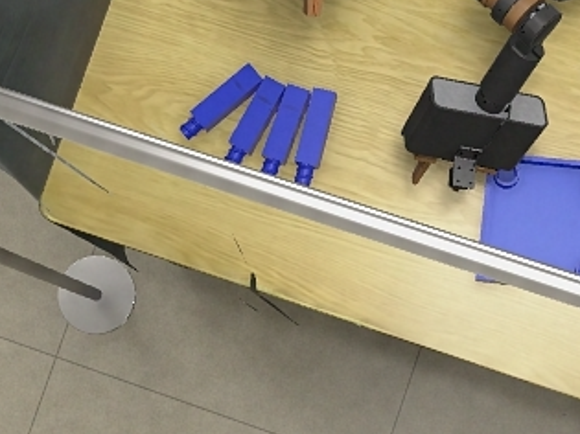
Between the spot at (x=321, y=324) and the blue table leg at pixel (x=310, y=133), the one that lies farther from the camera is the spot at (x=321, y=324).
The blue table leg at pixel (x=310, y=133) and the spot at (x=146, y=225) are 24 cm apart.
As the crow flies, the spot at (x=369, y=344) to the spot at (x=439, y=396) is 15 cm.
Measured from the camera, the farther of the spot at (x=367, y=8) and the spot at (x=439, y=396) is the spot at (x=439, y=396).
Relative to the camera, the spot at (x=369, y=344) sits at a depth of 274 cm.
Of the spot at (x=146, y=225) and the spot at (x=41, y=388), the one with the larger depth is the spot at (x=41, y=388).
The spot at (x=151, y=418) has a depth from the camera of 276 cm.
